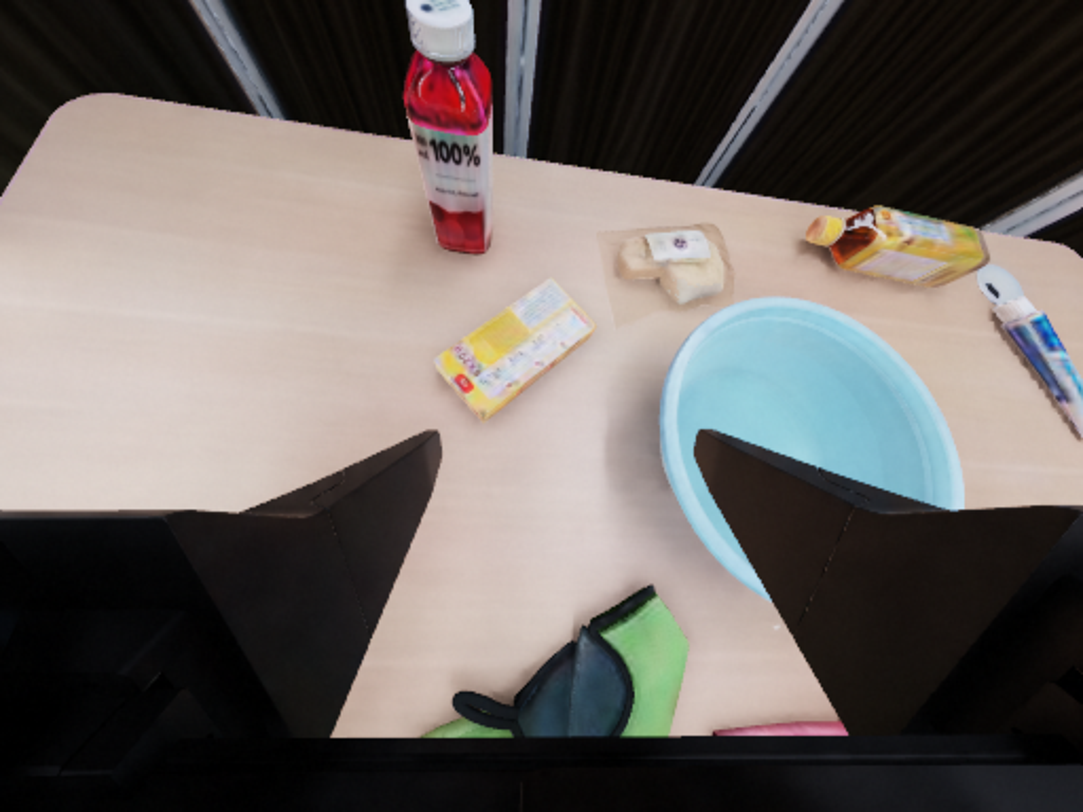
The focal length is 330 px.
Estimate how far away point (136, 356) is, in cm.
29.7
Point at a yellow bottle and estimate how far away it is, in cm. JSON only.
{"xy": [916, 250], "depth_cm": 39.3}
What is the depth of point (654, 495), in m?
0.326
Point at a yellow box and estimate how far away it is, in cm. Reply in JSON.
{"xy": [536, 326], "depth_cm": 32.5}
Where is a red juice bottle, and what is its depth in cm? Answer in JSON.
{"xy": [445, 123], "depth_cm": 23.7}
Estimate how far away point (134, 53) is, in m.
0.471
